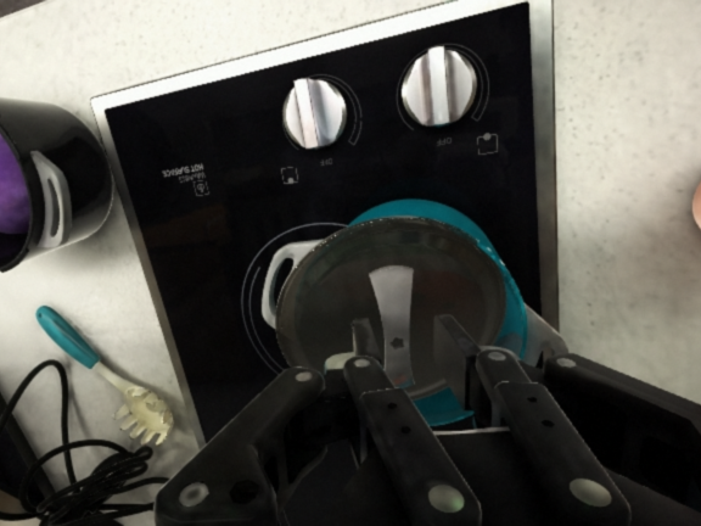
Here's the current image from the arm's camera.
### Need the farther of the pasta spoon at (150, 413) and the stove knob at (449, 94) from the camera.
The pasta spoon

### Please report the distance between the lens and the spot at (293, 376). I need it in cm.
12.0 cm

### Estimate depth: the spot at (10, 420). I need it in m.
0.410 m

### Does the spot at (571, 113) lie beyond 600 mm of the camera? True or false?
False

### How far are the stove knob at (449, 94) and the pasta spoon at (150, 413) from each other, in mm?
365 mm

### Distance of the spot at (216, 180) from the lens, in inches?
11.2 in

